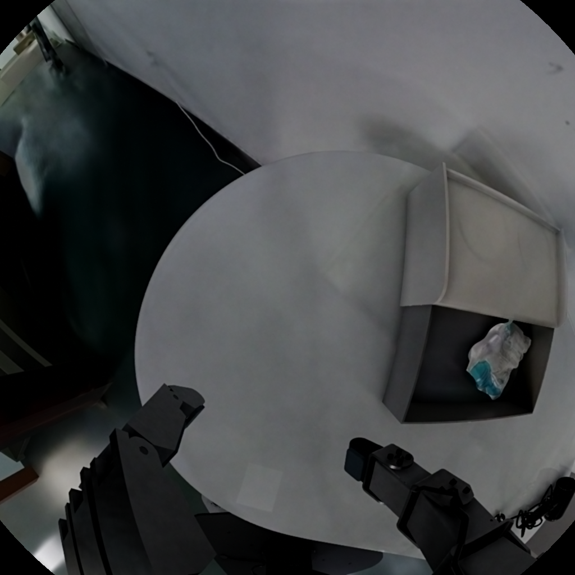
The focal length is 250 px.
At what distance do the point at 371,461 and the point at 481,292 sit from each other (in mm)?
190

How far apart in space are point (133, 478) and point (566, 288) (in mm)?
446

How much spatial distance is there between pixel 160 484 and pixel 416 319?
9.57 inches

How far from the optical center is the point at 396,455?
0.403 ft

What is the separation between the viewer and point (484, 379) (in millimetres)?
236

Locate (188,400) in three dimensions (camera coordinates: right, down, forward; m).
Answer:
(-0.060, 0.069, 0.136)

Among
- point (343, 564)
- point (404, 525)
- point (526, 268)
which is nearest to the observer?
point (404, 525)

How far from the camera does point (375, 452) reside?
0.13 meters

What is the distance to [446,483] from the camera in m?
0.09

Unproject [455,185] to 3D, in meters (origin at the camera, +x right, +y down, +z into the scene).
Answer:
(0.176, -0.107, 0.212)

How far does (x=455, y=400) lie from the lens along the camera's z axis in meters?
0.26

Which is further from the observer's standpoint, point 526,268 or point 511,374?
point 511,374

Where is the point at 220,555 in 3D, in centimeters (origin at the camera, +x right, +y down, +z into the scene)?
(-25.1, 100.0, 54.8)

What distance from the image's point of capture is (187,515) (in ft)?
0.17

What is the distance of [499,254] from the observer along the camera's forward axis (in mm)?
207

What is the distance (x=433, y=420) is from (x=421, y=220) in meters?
0.21

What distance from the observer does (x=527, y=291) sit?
0.20 m

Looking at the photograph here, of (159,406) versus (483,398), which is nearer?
(159,406)

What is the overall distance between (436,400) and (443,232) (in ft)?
0.67

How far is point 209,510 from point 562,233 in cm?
132.4

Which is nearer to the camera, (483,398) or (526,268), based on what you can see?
(526,268)

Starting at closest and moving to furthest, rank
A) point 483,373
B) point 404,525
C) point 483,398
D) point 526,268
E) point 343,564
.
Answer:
point 404,525
point 526,268
point 483,373
point 483,398
point 343,564

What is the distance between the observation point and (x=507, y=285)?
8.05 inches
